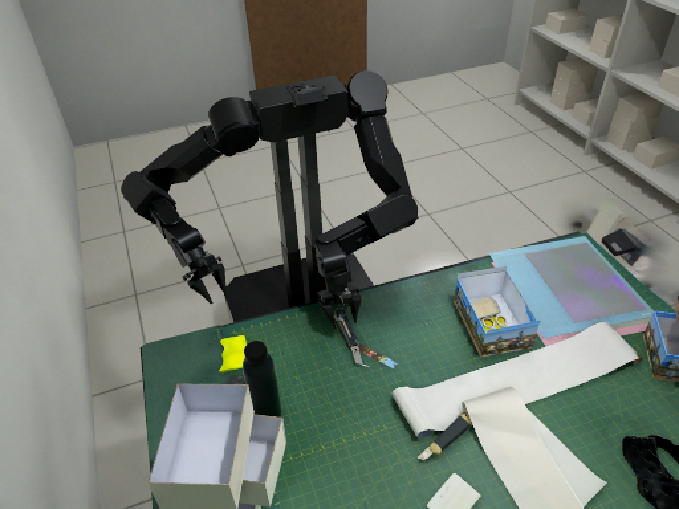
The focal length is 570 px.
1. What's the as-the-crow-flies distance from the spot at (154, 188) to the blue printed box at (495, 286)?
Just about 1.01 m.
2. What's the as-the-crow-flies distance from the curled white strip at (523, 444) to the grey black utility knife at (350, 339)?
Just about 0.49 m.
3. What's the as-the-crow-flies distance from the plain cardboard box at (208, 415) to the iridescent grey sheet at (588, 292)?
Just about 1.12 m.
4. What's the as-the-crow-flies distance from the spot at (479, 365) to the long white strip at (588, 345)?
Just about 0.29 m.
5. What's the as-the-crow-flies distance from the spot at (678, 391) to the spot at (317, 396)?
Just about 0.88 m.
